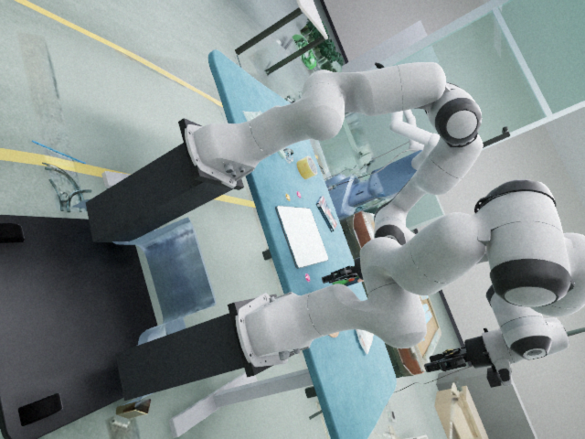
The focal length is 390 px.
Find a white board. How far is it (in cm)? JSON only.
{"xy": [304, 247], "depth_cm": 142.8}
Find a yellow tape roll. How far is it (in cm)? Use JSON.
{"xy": [310, 167], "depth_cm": 168.4}
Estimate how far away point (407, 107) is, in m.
0.97
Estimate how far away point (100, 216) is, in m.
1.27
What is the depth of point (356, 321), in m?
0.89
